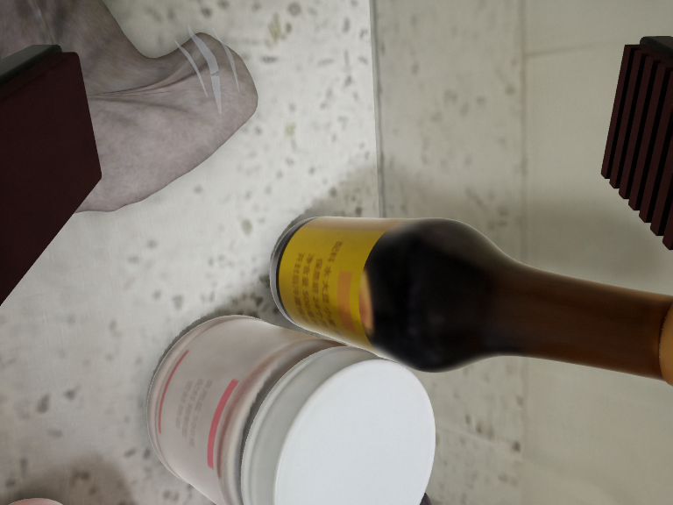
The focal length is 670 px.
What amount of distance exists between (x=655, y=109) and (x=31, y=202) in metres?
0.085

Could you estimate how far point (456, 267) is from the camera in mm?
290

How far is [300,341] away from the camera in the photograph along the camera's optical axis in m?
0.304

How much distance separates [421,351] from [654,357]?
0.324 feet

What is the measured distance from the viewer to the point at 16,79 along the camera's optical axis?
0.090 metres

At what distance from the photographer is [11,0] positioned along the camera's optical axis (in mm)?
266

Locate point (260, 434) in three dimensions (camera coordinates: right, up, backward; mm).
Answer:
(-30, -71, -264)

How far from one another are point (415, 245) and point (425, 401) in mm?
71

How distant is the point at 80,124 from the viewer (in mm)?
105

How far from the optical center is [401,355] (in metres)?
0.308

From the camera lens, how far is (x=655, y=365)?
23.3 cm

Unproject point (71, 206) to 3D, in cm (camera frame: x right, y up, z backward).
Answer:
(-4.0, 0.7, -10.1)

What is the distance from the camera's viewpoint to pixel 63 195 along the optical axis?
9.8 centimetres

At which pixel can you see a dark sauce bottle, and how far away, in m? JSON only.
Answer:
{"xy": [392, 309], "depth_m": 0.298}

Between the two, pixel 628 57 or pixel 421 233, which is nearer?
pixel 628 57

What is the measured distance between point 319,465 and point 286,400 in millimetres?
28

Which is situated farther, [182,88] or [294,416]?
[182,88]

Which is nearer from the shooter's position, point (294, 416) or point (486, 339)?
point (294, 416)
